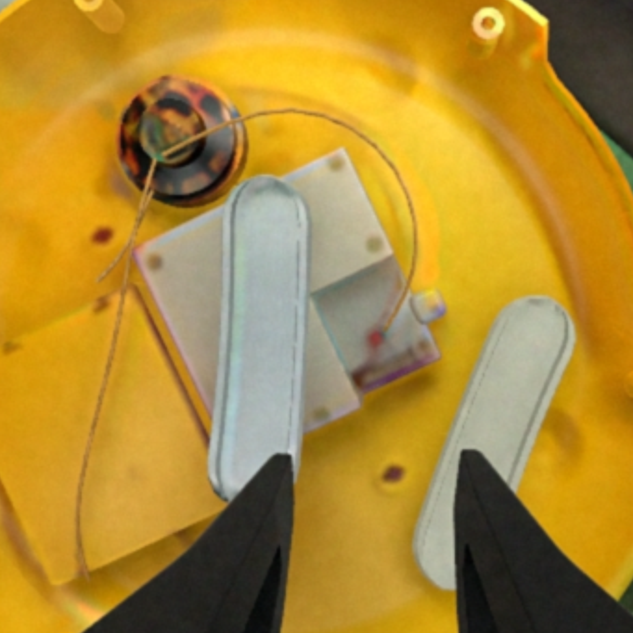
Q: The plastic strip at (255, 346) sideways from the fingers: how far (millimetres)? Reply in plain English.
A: For the plastic strip at (255, 346): 29 millimeters left.
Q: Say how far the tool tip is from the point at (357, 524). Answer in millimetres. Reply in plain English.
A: The fingertips are 66 millimeters from the point at (357, 524).
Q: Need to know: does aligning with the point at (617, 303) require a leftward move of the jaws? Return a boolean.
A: false
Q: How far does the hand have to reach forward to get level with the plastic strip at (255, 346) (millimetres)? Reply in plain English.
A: 46 millimeters from the fingertips.
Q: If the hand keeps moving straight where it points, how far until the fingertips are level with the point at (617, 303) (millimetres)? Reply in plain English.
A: That'd be 64 millimeters.
